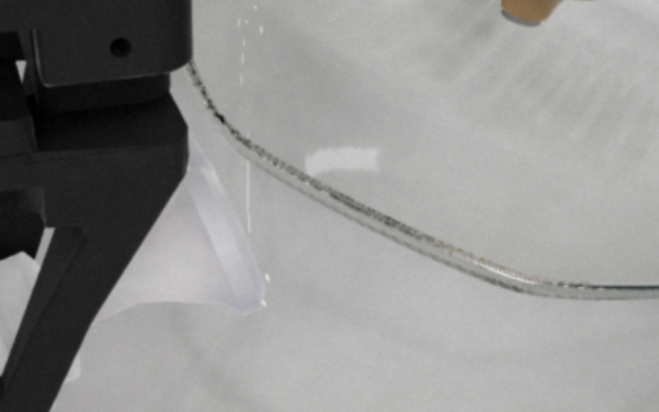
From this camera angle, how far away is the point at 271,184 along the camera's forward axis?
446 millimetres

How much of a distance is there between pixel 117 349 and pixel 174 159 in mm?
254

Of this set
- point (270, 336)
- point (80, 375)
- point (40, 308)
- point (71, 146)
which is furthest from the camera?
point (270, 336)

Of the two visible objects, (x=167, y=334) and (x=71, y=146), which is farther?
(x=167, y=334)

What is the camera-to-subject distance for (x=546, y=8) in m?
0.40

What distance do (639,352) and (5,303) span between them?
0.966 feet

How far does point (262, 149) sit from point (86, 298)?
0.584 ft

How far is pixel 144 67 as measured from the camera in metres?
0.11

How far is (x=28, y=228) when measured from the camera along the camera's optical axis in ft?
0.65

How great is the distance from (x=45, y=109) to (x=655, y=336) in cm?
32.2

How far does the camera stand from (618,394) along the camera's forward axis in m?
0.40

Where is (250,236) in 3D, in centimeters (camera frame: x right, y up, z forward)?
(-3.7, -1.4, 44.4)

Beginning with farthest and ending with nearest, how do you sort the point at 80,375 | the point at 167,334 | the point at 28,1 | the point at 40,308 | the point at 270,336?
the point at 270,336
the point at 167,334
the point at 80,375
the point at 40,308
the point at 28,1

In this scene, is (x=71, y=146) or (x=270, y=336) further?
(x=270, y=336)

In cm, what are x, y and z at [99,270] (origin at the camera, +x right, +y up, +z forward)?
(-3.6, -1.0, 14.8)

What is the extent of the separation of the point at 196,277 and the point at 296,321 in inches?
10.00

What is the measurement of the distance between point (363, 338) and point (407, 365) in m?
0.02

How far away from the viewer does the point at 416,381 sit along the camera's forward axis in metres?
0.41

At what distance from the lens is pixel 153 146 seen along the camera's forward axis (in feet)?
0.43

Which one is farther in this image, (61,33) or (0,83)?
(0,83)

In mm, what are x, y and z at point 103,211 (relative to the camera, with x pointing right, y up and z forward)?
(-33, -1, 136)

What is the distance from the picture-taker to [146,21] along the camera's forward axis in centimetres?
10.9

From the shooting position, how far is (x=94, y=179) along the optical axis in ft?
0.42
